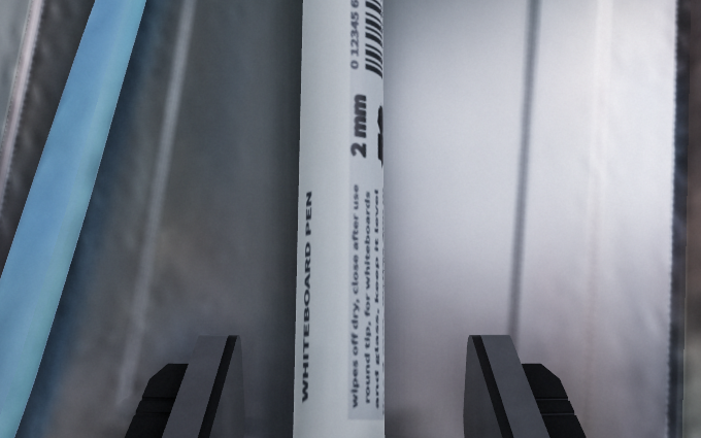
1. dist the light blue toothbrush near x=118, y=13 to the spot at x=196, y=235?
5.0 cm
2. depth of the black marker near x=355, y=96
17.2 cm
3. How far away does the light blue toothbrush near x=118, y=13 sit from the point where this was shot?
18.4 cm
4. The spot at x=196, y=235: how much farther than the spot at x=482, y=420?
4.5 cm
